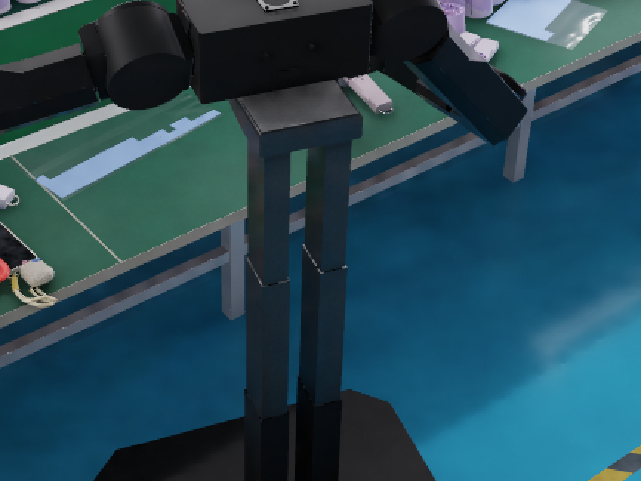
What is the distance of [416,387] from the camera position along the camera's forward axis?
3294mm

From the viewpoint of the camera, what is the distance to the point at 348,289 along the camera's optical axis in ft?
11.644

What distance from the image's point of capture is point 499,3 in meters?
3.250

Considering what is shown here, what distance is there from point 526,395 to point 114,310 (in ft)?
3.076

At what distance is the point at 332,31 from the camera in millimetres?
2076

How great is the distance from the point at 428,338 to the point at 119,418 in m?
0.746

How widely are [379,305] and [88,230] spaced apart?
42.54 inches

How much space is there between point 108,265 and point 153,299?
98.4 cm

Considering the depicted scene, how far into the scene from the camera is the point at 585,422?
10.571 ft

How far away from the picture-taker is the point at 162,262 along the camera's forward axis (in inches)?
142.01

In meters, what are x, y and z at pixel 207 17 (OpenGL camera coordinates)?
(-0.157, 0.313, -2.032)

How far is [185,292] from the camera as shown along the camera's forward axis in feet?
11.559

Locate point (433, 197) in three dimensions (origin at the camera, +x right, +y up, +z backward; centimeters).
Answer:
(29.7, 11.4, -384.7)

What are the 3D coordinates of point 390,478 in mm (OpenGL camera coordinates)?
(131, -449, -2755)

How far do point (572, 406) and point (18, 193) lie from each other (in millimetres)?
1341

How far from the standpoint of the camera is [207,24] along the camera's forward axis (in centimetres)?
201.6

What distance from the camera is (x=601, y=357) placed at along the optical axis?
3.387 m

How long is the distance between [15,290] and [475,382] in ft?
4.095
